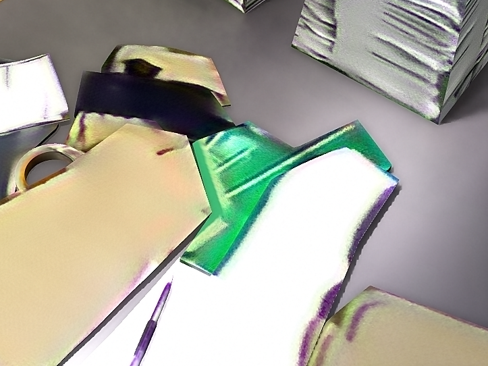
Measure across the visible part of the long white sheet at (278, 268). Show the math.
True size ≈ 10.6 cm
Edges: (231, 244), (335, 298)
Apparent size = √((335 − 231)² + (298 − 244)²) = 117 px
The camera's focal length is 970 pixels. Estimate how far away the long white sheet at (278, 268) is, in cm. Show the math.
Depth = focal length × true size ÷ apparent size = 970 × 10.6 ÷ 117 = 87.9 cm
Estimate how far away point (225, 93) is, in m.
1.042
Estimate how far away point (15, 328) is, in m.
0.856
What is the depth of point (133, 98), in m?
1.034
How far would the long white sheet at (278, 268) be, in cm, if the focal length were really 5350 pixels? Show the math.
Depth = focal length × true size ÷ apparent size = 5350 × 10.6 ÷ 117 = 484.7 cm
